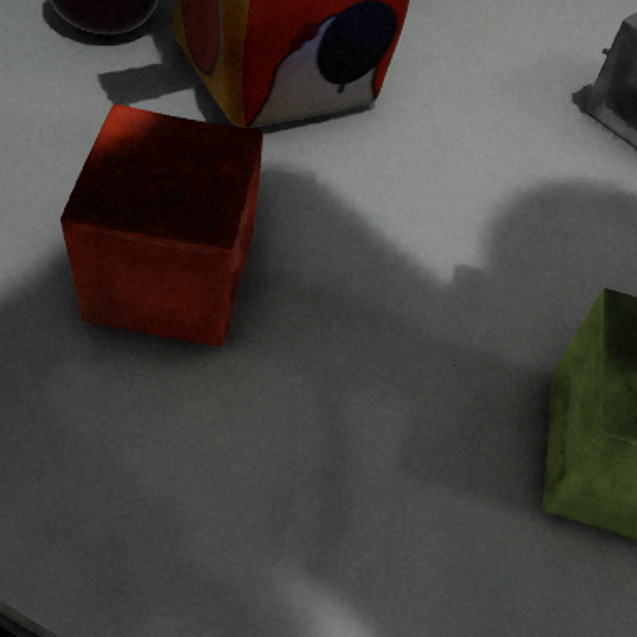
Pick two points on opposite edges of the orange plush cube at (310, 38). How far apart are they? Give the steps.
Real size: about 10.5 cm
Endpoints: (175, 38), (398, 38)
Size in pixels = 398 - 175 = 223 px
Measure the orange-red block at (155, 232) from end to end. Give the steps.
Real size: about 7.6 cm
Endpoints: (137, 331), (177, 116)
Size in pixels = sqrt((177 - 137)^2 + (331 - 116)^2) = 219 px
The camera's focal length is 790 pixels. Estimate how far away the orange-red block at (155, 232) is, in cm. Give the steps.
Depth = focal length * real size / size in pixels = 790 * 7.6 / 219 = 27.4 cm
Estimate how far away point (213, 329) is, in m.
0.272
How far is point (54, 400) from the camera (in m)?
0.257
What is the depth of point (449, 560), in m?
0.240
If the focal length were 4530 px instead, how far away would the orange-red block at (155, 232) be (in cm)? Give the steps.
Depth = focal length * real size / size in pixels = 4530 * 7.6 / 219 = 157.2 cm
